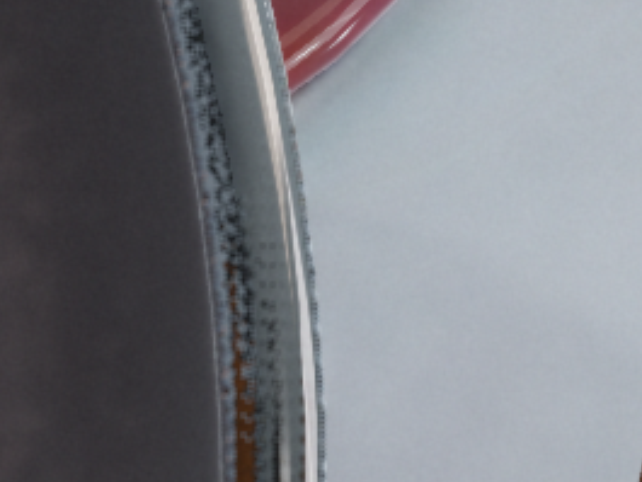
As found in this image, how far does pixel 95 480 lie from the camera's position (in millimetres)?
241

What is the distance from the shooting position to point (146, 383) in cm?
23.2

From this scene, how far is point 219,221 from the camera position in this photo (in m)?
0.104

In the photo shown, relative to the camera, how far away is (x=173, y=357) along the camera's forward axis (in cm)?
22.6

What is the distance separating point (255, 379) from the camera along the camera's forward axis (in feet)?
0.342

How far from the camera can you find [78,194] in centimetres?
24.5
